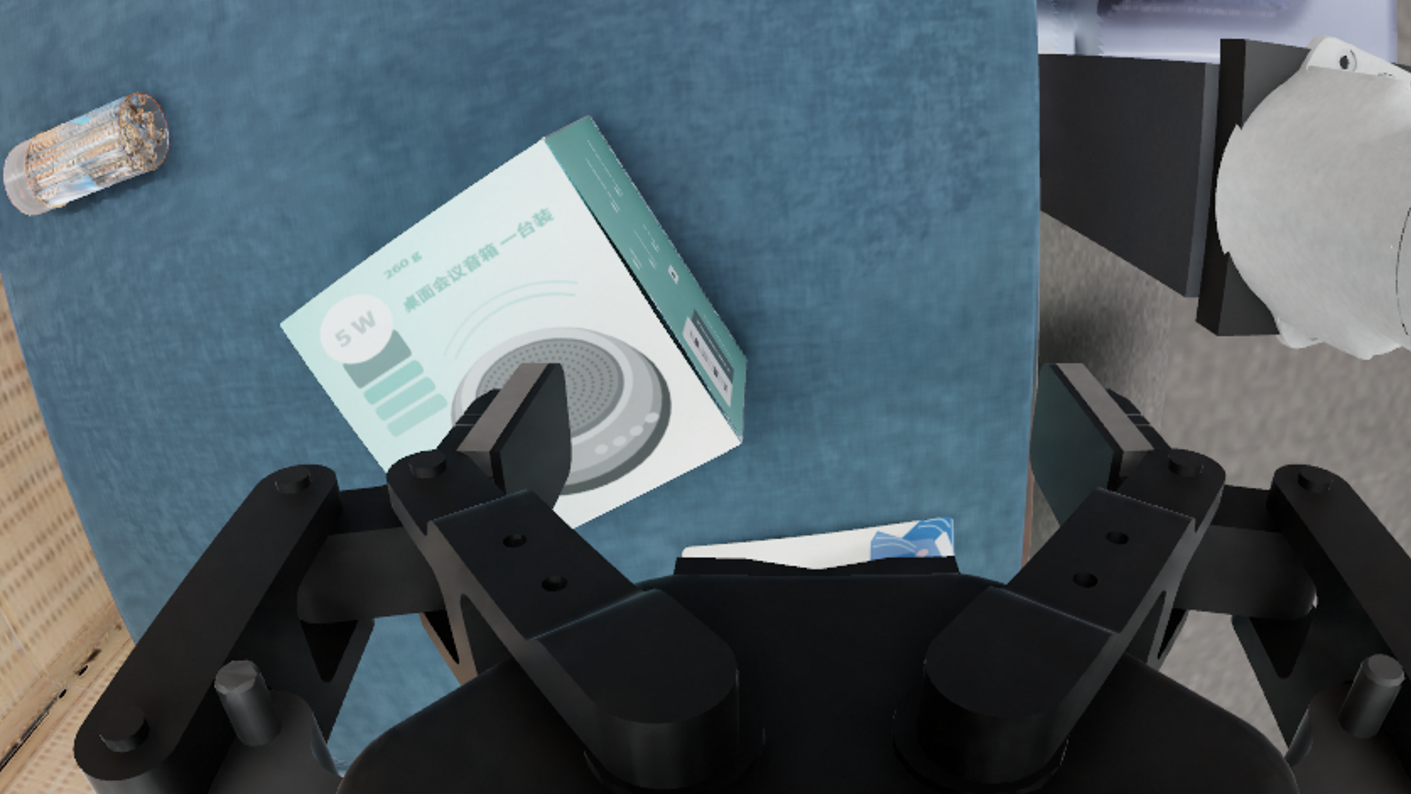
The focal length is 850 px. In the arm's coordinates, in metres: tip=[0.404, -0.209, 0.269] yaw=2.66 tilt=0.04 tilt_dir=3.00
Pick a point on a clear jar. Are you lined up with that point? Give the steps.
Clear jar: pixel (122, 144)
Going straight down, the gripper lands at: (765, 172)
Error right in the image ≈ -0.361 m
Error up in the image ≈ 0.044 m
Image right, in the arm's axes = (cos(yaw), sin(yaw)) = (cos(2.66), sin(2.66)) = (-0.886, 0.463)
Image up, in the arm's axes = (-sin(yaw), cos(yaw)) = (-0.463, -0.886)
Move = error right × image right + error up × image up = -0.361 × (-0.886, 0.463) + 0.044 × (-0.463, -0.886) = (0.299, -0.206) m
New position = tip + move = (0.404, -0.209) + (0.299, -0.206) = (0.703, -0.415) m
Distance to move = √(0.299² + (-0.206)²) = 0.363 m
Lined up (within 0.02 m)? 0.363 ≥ 0.02, so no
